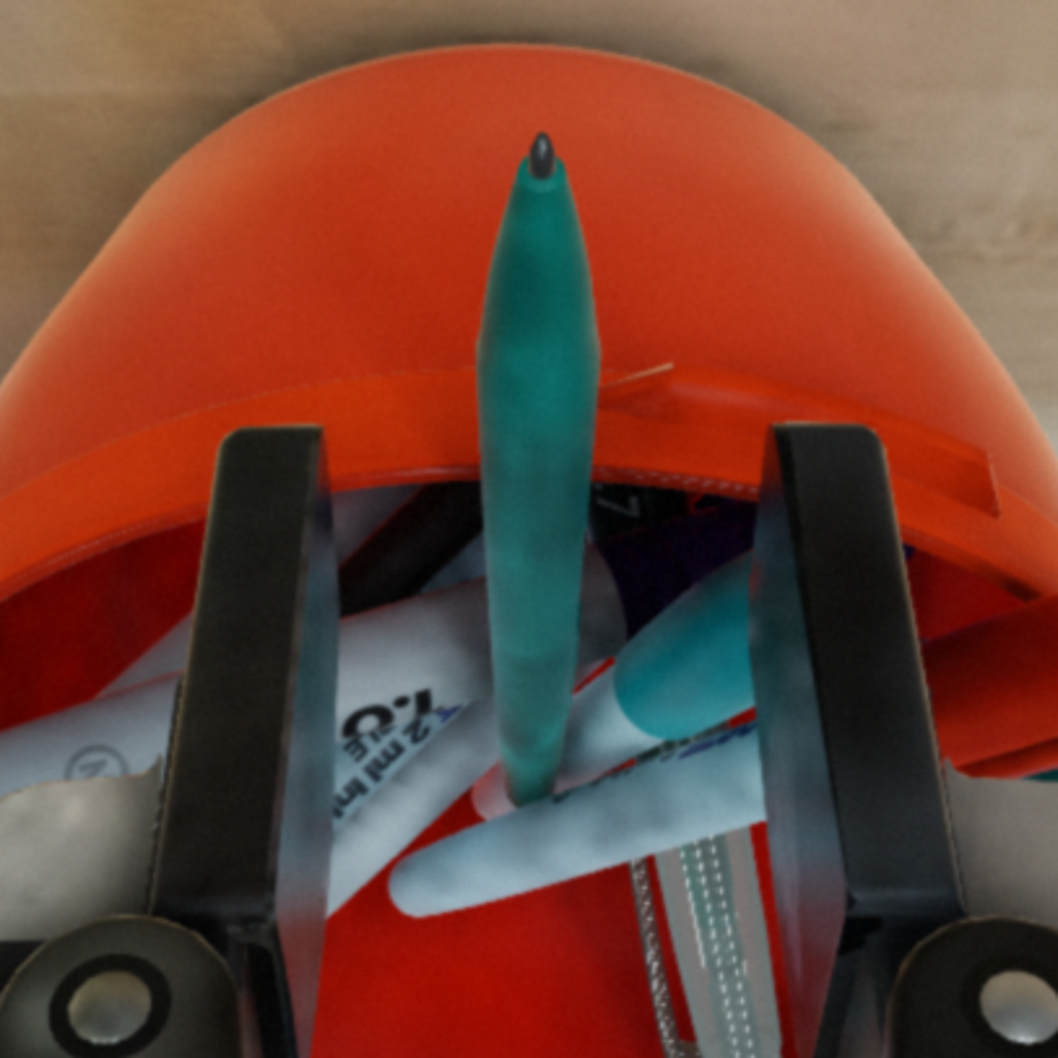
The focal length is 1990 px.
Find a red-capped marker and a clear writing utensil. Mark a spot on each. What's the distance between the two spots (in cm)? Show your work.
Red-capped marker: at (716, 783), depth ≈ 20.0 cm
Clear writing utensil: at (697, 913), depth ≈ 23.9 cm
Offset in the image plane ≈ 2.2 cm
Depth offset = 23.9 − 20.0 = 3.9 cm
Total distance = √(offset in the image plane² + depth offset²) = √(2.2² + 3.9²) = 4.5 cm
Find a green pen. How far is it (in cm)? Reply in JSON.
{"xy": [518, 497], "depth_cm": 14.3}
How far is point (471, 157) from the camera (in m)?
0.20
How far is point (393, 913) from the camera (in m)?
0.28
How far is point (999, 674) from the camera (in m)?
0.17
